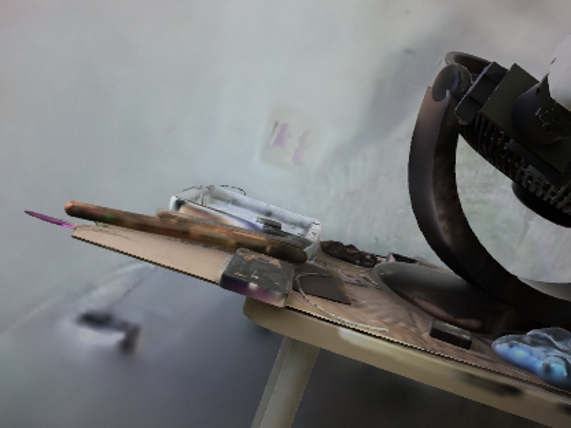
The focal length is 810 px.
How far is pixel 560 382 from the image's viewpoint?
2.938ft

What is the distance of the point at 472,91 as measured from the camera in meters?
0.846

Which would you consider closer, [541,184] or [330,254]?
[541,184]

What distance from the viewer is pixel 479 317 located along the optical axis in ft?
3.354

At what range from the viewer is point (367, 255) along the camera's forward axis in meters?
1.247

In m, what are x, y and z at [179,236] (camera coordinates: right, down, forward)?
(-0.134, 0.029, 1.016)

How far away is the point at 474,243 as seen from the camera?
1060 millimetres

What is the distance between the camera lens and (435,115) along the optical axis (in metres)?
1.025

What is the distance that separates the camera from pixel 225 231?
1038 millimetres

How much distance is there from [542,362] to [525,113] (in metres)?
0.292

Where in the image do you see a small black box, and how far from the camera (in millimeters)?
[465,339], 940 millimeters

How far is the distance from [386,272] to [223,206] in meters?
0.332

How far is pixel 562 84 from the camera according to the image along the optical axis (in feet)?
1.984

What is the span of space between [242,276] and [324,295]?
133mm

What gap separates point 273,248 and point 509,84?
0.369 meters

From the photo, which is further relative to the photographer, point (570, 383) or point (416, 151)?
point (416, 151)

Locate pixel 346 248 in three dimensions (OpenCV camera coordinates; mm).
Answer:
(92, 53, 1230)

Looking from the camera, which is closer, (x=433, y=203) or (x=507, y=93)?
(x=507, y=93)
